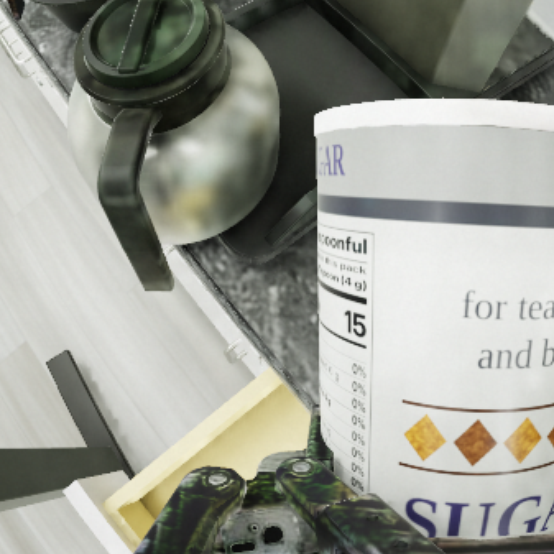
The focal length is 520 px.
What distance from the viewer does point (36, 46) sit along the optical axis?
522 millimetres

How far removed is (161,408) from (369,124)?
49.25 inches

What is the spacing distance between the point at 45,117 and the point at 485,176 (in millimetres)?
1701

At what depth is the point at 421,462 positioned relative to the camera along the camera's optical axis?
0.335ft

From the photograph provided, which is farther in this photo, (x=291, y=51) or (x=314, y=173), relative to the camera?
(x=291, y=51)

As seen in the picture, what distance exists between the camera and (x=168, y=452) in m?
0.466

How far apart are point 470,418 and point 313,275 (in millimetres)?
345

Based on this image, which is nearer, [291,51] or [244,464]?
[291,51]

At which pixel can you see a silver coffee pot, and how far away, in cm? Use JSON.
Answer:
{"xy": [145, 180], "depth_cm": 34.0}

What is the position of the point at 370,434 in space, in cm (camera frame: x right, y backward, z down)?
(2.0, -10.9, 3.4)

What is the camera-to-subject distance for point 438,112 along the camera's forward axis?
0.287ft

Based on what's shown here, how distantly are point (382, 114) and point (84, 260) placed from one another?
4.563ft

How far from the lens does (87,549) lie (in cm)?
115.0

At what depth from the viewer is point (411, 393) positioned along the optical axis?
10.1cm

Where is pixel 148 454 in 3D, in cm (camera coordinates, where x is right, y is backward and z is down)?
(-32.5, -122.4, 43.2)

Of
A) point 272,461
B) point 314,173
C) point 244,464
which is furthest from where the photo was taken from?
point 244,464

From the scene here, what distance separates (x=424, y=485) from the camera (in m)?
0.103

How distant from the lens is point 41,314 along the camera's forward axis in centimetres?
133.0
